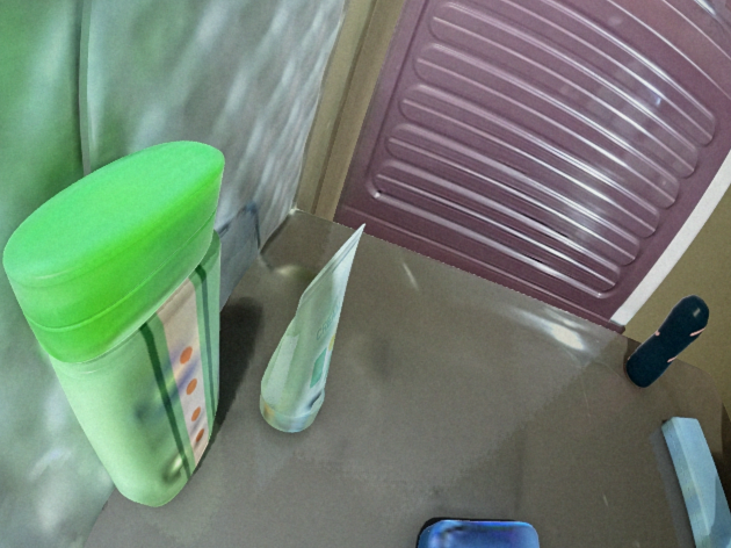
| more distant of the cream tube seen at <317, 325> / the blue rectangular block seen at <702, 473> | The blue rectangular block. |
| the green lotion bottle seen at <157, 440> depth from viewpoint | 4 inches. |
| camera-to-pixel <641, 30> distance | 10 inches. |
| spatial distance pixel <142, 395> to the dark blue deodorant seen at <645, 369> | 16 inches. |
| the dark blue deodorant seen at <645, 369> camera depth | 12 inches. |
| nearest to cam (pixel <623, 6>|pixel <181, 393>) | Pixel <181, 393>. |
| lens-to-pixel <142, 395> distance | 4 inches. |
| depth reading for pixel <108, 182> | 3 inches. |
